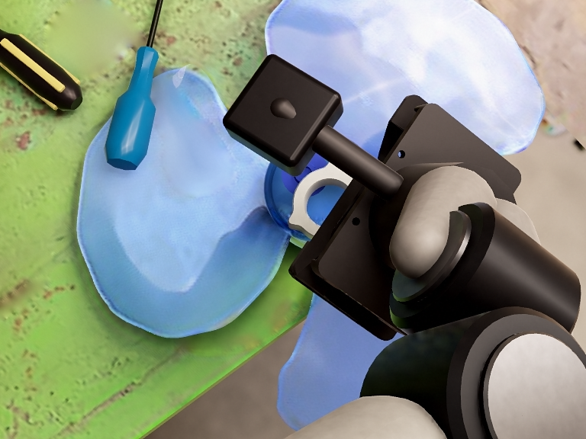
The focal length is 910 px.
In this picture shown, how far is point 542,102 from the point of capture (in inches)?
25.27

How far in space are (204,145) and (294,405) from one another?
0.637 feet

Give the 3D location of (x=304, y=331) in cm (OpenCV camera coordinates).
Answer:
(0.7, 7.6, 61.8)

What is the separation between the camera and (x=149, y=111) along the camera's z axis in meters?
0.642

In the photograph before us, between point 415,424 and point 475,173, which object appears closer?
point 415,424

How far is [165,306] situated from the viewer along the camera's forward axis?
608 millimetres

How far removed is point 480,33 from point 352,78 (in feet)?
0.319

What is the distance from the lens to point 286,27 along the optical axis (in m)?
0.639

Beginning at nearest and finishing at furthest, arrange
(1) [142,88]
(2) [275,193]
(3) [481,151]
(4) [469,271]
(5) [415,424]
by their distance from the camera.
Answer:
(5) [415,424] < (4) [469,271] < (3) [481,151] < (2) [275,193] < (1) [142,88]

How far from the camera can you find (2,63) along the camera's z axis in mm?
667

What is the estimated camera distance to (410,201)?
1.204 ft

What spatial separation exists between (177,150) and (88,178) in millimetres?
66

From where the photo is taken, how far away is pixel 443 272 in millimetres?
326

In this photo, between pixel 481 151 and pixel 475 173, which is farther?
pixel 481 151

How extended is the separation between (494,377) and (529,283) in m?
0.065

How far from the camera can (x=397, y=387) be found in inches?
11.62

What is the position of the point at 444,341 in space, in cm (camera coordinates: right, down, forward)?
(4.8, 3.8, 28.7)
